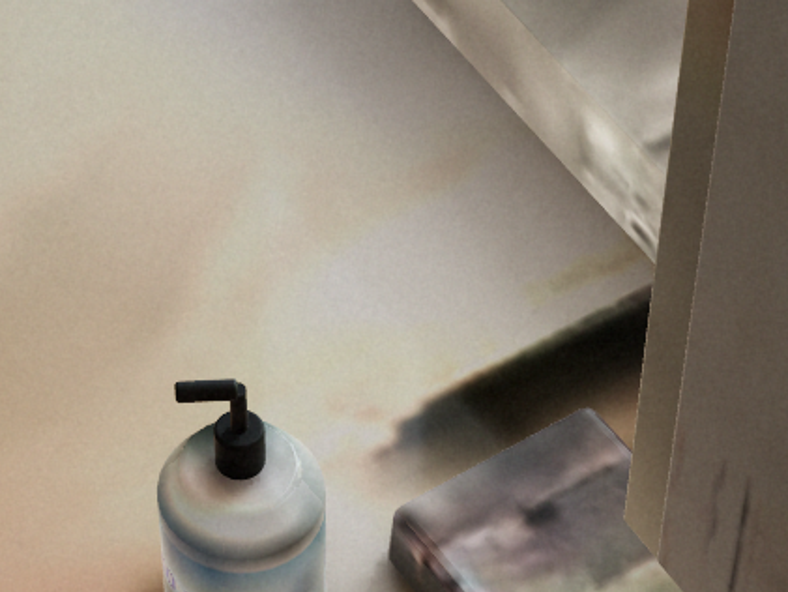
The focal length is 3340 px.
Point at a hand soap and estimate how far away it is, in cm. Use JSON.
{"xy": [233, 536], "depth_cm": 155.6}
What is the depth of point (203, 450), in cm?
157.3
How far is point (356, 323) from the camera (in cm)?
177.4
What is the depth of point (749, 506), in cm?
112.4
